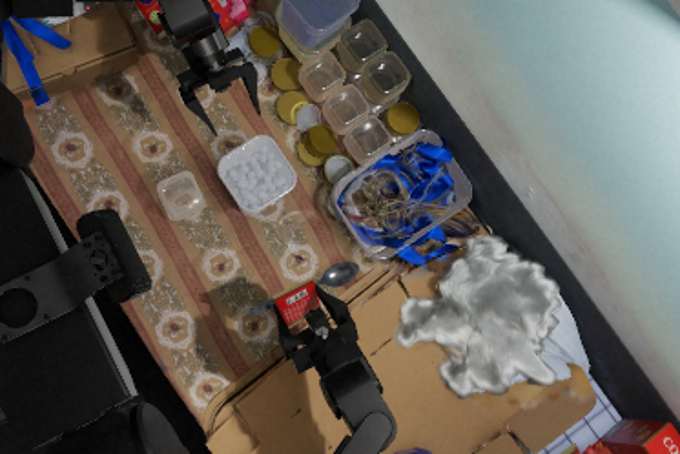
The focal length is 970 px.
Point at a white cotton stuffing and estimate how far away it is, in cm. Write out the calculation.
Pixel: (504, 310)
Edges: (441, 277), (553, 383)
Size in the image = sqrt((553 - 441)**2 + (383 - 277)**2) = 154 px
Actual size ~ 24.6 cm
Depth = focal length * actual size / size in the image = 970 * 24.6 / 154 = 154.9 cm
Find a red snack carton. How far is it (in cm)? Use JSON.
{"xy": [640, 449], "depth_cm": 149.4}
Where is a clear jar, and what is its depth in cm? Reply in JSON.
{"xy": [365, 141], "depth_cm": 160.8}
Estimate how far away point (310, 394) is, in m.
1.57
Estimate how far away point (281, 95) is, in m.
1.67
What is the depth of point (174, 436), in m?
1.04
